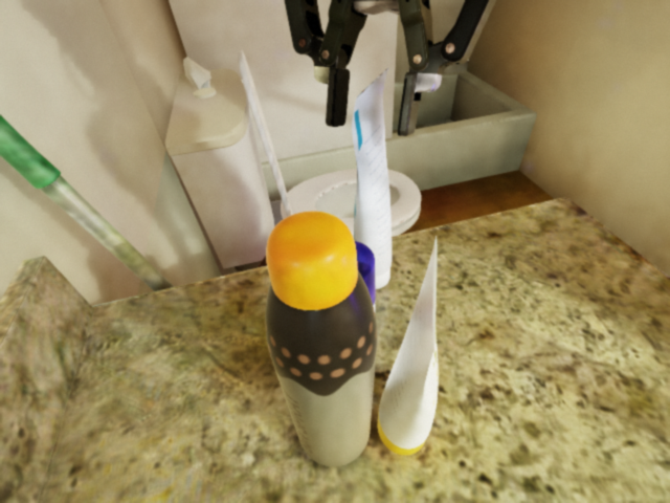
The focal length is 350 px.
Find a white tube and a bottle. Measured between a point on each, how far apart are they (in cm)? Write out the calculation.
White tube: at (407, 437), depth ≈ 19.9 cm
Bottle: at (307, 293), depth ≈ 12.0 cm
Difference across the image ≈ 10.4 cm
Depth difference = 19.9 - 12.0 = 7.9 cm
Straight-line distance = √(difference across the image² + depth difference²) = √(10.4² + 7.9²) = 13.1 cm
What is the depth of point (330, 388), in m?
0.151
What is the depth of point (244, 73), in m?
0.841
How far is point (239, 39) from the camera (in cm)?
123.2
